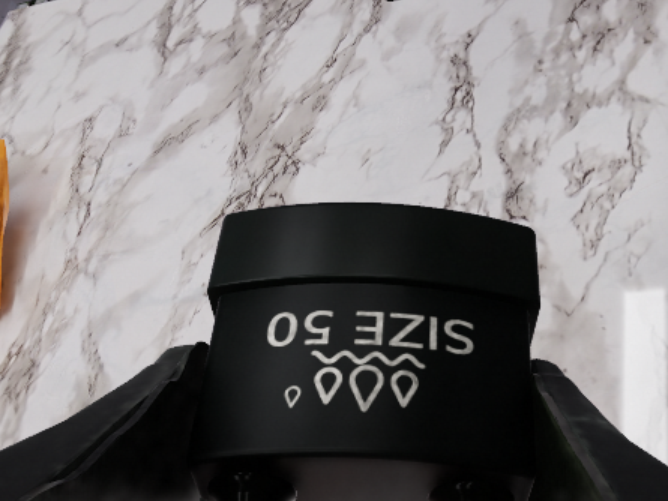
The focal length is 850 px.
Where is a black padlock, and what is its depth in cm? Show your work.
Position in the image: (324, 386)
Opposite edges: (195, 415), (534, 415)
Apparent span = 534 − 195 = 339 px
True span ≈ 5.2 cm
Depth = focal length × true span ÷ apparent span = 850 × 5.2 ÷ 339 = 13.0 cm
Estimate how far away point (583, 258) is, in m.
0.42
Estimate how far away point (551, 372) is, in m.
0.14
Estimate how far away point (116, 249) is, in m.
0.56
